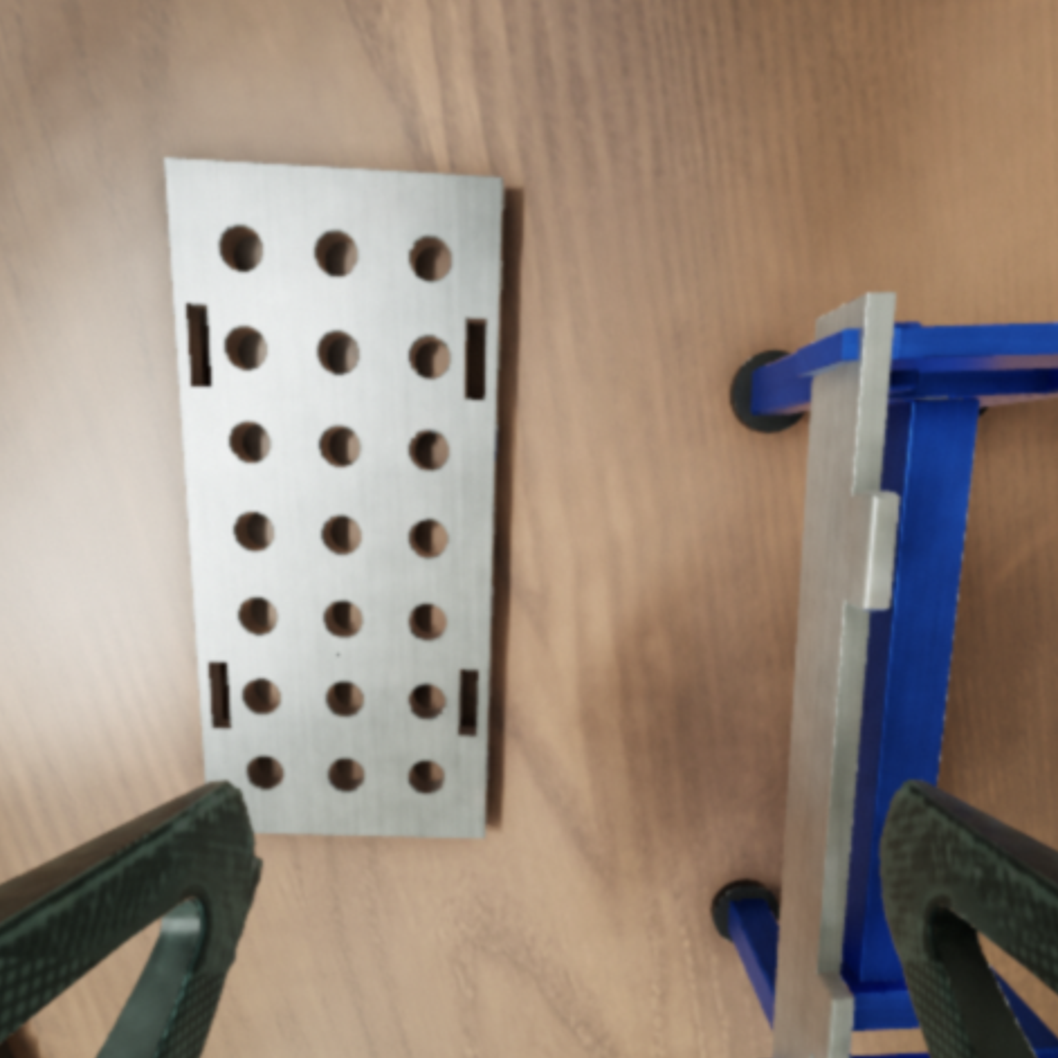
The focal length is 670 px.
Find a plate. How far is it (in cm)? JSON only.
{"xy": [203, 236], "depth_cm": 17.0}
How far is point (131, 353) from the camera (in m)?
0.18
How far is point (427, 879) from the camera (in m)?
0.22
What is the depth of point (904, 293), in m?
0.18
